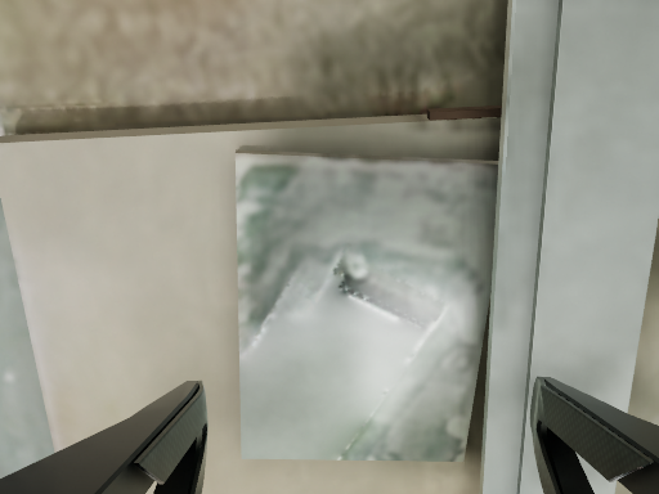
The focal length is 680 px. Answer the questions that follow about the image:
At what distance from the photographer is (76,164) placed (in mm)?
184

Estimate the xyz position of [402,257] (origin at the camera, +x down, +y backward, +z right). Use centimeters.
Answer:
(0.3, -19.6, 2.1)

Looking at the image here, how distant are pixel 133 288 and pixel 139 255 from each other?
0.01m

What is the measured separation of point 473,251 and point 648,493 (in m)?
0.09

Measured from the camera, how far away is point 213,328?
0.675ft

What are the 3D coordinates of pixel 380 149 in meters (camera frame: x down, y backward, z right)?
(-0.027, -0.187, 0.014)

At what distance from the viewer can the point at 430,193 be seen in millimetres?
189

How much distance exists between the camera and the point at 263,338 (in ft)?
0.67

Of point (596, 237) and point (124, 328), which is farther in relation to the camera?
point (124, 328)

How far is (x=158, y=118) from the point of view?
0.19 metres

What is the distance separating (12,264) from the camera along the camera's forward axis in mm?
242

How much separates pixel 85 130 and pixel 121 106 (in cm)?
1.3

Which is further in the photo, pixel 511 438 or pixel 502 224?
pixel 511 438

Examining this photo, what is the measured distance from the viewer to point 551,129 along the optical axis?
16.9cm

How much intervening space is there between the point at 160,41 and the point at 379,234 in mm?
80

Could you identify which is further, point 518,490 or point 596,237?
point 518,490

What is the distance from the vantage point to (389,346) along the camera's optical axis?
0.21 meters
